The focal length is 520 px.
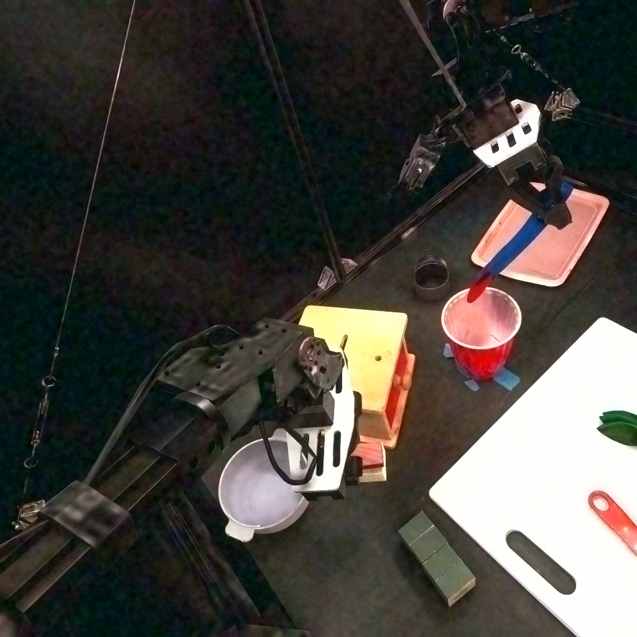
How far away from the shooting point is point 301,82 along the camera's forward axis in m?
0.672

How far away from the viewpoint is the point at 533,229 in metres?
0.534

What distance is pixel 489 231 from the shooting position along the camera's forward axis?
88.2cm

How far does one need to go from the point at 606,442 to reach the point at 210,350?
513 mm

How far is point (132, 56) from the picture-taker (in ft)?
1.750

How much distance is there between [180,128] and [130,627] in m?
0.611

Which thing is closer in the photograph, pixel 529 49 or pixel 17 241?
pixel 17 241

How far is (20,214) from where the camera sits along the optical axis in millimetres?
545

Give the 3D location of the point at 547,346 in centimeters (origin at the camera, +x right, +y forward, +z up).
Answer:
(32.6, 73.3, -3.9)

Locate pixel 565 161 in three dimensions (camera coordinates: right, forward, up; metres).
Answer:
(0.460, 0.960, 0.292)

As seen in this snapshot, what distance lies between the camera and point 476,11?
433 mm

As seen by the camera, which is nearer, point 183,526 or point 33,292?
point 33,292

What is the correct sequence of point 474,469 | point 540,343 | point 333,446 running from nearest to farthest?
point 333,446 < point 474,469 < point 540,343

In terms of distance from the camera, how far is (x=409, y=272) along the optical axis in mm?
886

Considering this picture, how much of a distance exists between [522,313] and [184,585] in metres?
0.602

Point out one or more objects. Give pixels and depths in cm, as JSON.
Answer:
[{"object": "metal cookie cutter", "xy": [440, 270], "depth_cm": 84.3}, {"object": "blue handled utensil", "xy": [505, 260], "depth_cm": 56.8}, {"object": "red plastic cup", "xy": [482, 337], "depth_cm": 75.1}]

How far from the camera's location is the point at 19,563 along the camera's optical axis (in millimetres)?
239

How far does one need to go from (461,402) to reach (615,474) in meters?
0.197
